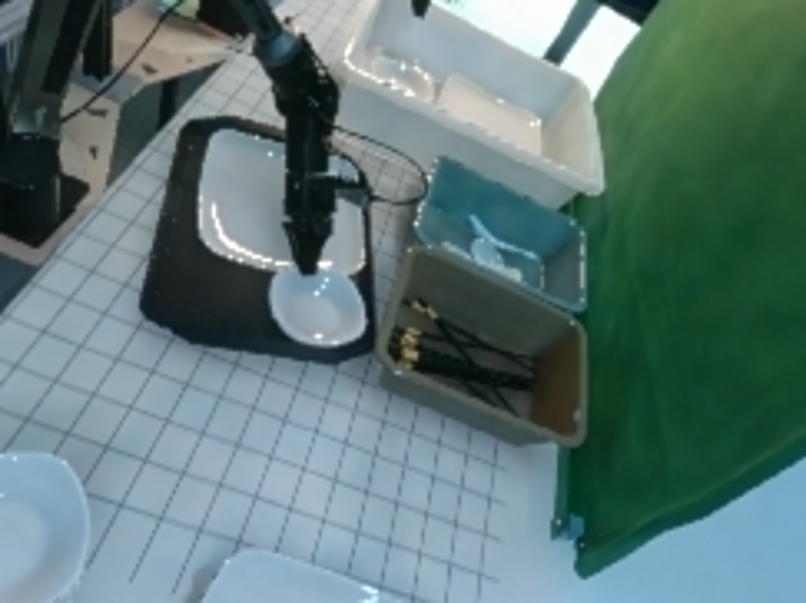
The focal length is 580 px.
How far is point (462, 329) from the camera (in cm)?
88.2
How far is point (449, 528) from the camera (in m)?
0.705
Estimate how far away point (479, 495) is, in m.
0.748
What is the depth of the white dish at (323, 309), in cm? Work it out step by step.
Physical span: about 12.4 cm
Edge pixels: (272, 308), (364, 308)
Span in the image = 364 - 272 = 92 px
Distance = focal length * physical span / span in the image = 580 * 12.4 / 92 = 78.2 cm
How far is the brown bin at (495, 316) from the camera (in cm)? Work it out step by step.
Physical span: about 30.0 cm
Edge pixels: (388, 310), (586, 396)
Span in the image = sqrt((586 - 388)^2 + (396 - 310)^2) = 216 px
Distance = focal length * physical span / span in the image = 580 * 30.0 / 216 = 80.6 cm
